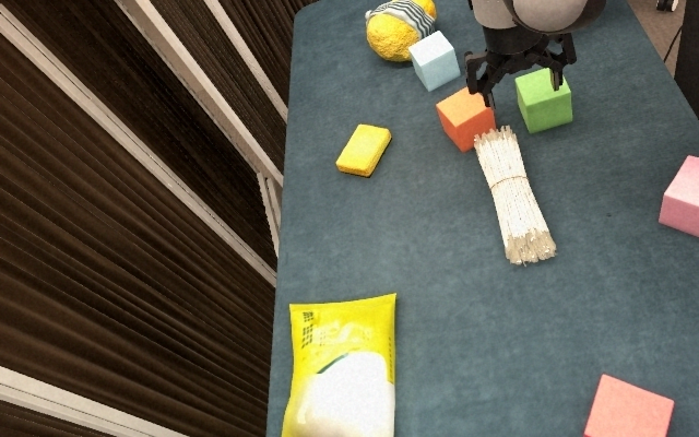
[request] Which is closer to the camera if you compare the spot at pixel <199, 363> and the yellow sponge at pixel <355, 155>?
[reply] The yellow sponge at pixel <355, 155> is closer.
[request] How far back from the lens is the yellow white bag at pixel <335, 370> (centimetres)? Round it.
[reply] Maybe 71 centimetres.
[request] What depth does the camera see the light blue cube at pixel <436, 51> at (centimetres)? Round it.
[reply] 97 centimetres from the camera.
